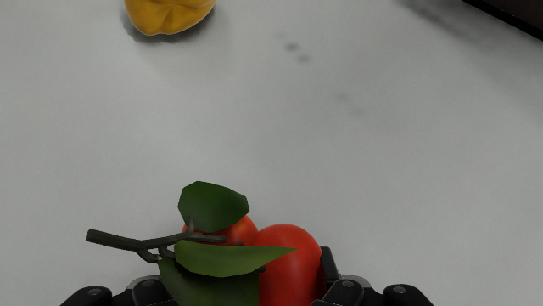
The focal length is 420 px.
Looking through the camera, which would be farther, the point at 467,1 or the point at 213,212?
the point at 467,1

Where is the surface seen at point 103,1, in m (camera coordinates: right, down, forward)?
(-0.160, -0.145, 0.398)

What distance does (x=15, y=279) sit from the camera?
230 mm

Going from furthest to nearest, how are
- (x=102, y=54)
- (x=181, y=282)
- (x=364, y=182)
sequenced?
(x=102, y=54), (x=364, y=182), (x=181, y=282)

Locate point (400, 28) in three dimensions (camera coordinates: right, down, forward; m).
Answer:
(0.117, -0.113, 0.380)

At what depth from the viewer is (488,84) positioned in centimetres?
33.5

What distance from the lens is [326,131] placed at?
30.2 centimetres

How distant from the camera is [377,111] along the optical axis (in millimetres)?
315

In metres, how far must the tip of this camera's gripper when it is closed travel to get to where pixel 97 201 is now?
0.115

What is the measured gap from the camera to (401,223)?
0.256 m

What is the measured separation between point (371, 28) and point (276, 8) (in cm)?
9.1

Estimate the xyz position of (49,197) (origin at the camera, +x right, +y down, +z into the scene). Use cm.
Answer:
(-14.0, 2.8, 26.3)

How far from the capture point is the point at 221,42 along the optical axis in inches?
14.30

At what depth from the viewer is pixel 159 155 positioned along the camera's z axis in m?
0.285

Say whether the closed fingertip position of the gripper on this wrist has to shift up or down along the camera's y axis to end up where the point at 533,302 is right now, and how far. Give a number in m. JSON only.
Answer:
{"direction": "down", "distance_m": 0.026}

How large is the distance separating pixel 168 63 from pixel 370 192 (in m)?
0.194

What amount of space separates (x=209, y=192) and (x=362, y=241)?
0.349 ft

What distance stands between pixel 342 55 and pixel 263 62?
68mm

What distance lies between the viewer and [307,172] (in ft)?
0.914

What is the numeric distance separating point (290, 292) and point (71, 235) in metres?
0.144

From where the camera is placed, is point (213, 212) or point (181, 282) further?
point (213, 212)

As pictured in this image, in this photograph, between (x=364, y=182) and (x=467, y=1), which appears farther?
(x=467, y=1)

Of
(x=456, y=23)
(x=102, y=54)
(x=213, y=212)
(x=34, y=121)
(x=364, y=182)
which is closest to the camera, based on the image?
(x=213, y=212)

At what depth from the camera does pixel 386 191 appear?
0.887ft

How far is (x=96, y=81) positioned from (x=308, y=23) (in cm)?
19.1

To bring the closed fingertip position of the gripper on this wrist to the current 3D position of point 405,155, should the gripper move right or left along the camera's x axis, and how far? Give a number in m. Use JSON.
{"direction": "right", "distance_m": 0.102}

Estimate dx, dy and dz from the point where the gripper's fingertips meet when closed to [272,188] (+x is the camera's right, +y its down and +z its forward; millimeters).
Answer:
(10, -32, 59)
